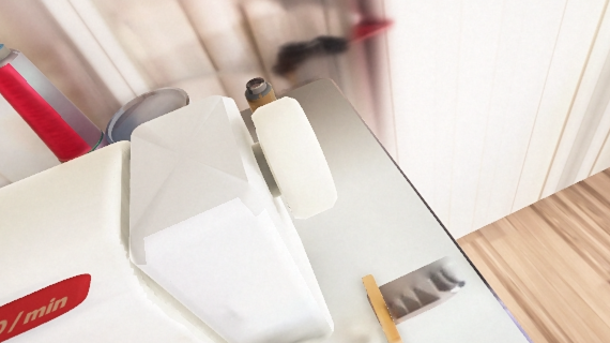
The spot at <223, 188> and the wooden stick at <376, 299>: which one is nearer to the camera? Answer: the spot at <223, 188>
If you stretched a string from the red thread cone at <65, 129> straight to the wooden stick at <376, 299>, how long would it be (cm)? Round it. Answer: 40 centimeters
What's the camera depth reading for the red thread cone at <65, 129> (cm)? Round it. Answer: 45 centimeters
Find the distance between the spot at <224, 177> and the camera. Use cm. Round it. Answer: 21 centimeters
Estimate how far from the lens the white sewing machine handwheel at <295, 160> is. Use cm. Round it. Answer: 22 centimeters
